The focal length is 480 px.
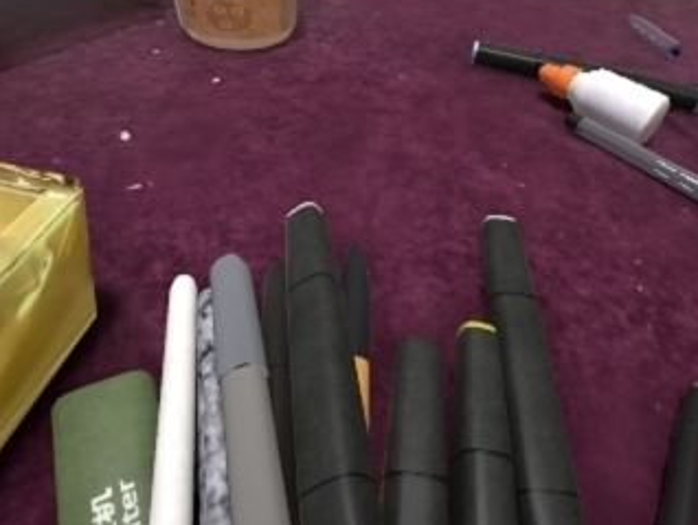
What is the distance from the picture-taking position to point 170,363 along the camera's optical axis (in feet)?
0.43

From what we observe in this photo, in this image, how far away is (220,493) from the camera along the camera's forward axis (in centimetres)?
11.3

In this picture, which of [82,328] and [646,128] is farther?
[646,128]

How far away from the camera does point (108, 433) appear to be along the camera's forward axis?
123 millimetres

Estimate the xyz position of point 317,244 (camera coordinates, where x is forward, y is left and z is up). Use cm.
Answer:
(15.5, 1.0, 0.6)

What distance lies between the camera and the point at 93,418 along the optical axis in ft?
0.41

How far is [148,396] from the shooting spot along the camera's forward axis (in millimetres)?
131

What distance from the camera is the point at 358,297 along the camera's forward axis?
0.15 meters

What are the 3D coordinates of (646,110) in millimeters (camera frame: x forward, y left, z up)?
(221, -148, 75)

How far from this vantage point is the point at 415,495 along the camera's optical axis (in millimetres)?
114

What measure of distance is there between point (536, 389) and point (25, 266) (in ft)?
0.43

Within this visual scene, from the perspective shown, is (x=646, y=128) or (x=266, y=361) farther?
(x=646, y=128)

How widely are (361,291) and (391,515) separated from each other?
2.51 inches

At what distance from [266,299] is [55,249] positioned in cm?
5.7

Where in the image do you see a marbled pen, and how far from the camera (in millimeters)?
[214, 490], 113 millimeters

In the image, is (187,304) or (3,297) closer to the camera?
(3,297)

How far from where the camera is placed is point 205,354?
0.457 feet

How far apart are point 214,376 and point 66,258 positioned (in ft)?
0.16
